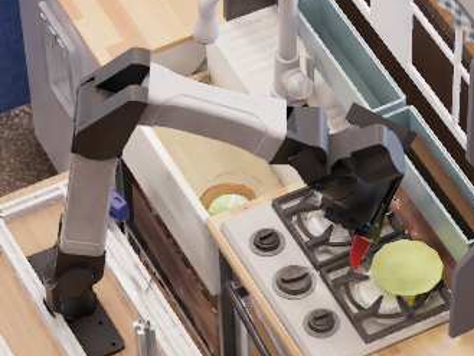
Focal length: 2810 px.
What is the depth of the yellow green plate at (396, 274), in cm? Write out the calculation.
True size ~ 9.5 cm
Edges: (371, 263), (442, 272)
Size in pixels = sqrt((442 - 371)**2 + (272 - 263)**2) = 72 px
Distance from the camera = focal length * true size / size in pixels = 2810 * 9.5 / 72 = 370.8 cm
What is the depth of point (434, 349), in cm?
370.7
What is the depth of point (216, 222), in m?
3.829
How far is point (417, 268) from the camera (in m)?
3.750
